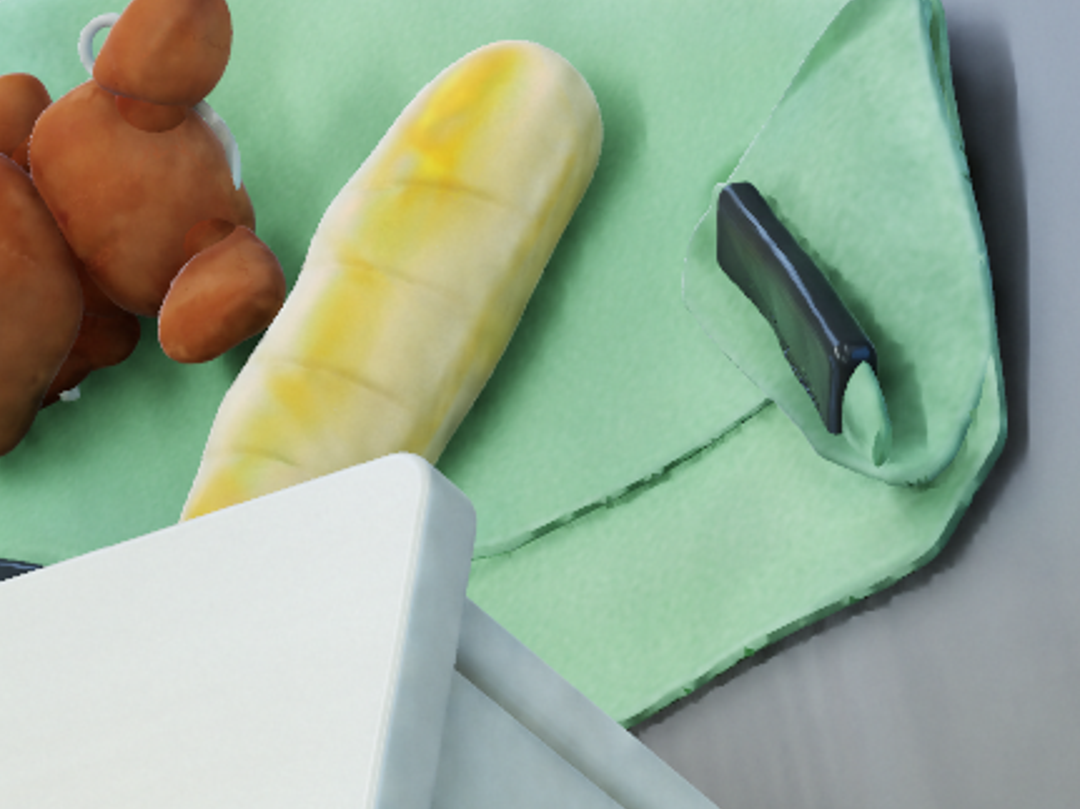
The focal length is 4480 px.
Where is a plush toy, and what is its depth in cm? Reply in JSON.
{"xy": [101, 189], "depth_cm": 70.0}
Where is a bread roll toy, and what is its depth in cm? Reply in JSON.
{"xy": [412, 249], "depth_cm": 65.6}
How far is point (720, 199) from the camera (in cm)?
64.1
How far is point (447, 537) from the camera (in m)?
0.485
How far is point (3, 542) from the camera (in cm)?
70.8
